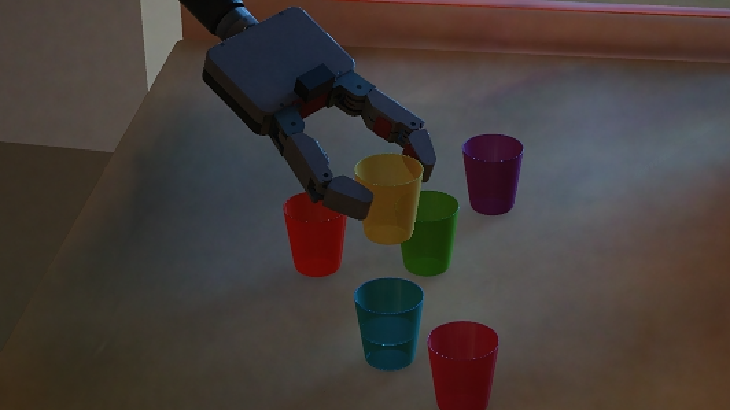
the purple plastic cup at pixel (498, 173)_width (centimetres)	7
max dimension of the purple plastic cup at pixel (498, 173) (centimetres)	11
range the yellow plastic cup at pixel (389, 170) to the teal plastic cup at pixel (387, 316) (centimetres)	20
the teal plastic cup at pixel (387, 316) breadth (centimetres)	7
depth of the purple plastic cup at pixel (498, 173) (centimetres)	249
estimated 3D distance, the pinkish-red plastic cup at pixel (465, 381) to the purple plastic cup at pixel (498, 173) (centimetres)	45
